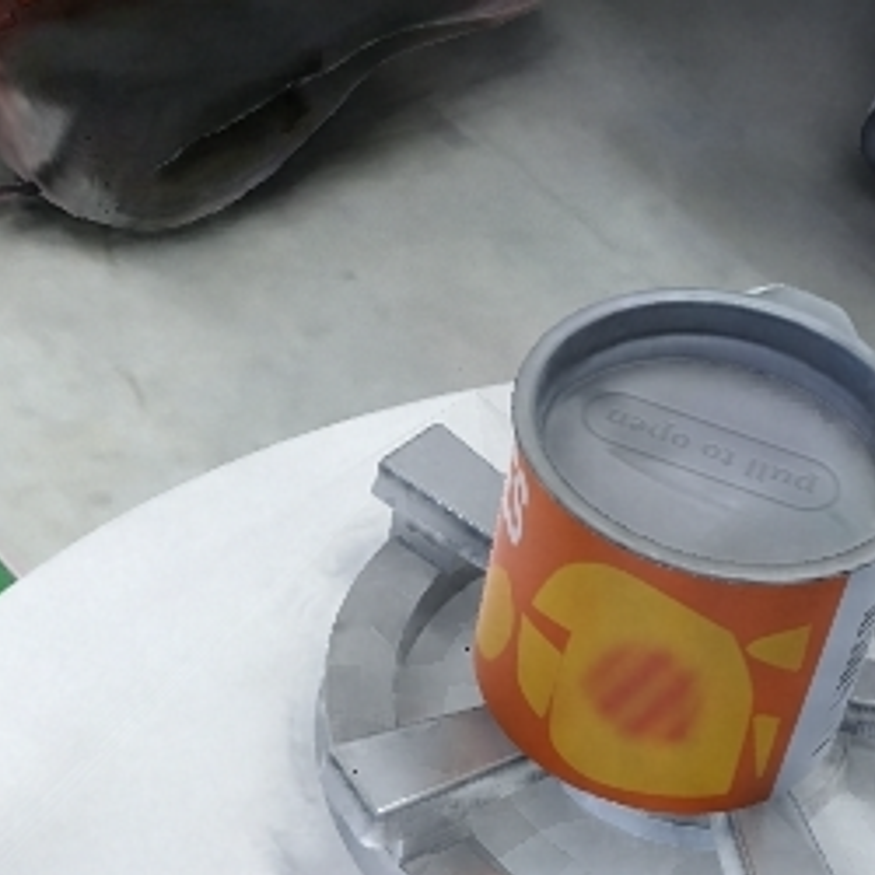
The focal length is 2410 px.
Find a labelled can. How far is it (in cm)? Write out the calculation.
Pixel: (624, 652)
Endpoints: (483, 601), (850, 696)
Span in the image = sqrt((850 - 483)^2 + (696 - 601)^2) = 379 px
Physical span: about 6.0 cm
Depth = focal length * physical span / span in the image = 2410 * 6.0 / 379 = 38.2 cm
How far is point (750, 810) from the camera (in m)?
0.391
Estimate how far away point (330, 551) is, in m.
0.458
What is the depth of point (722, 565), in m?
0.347
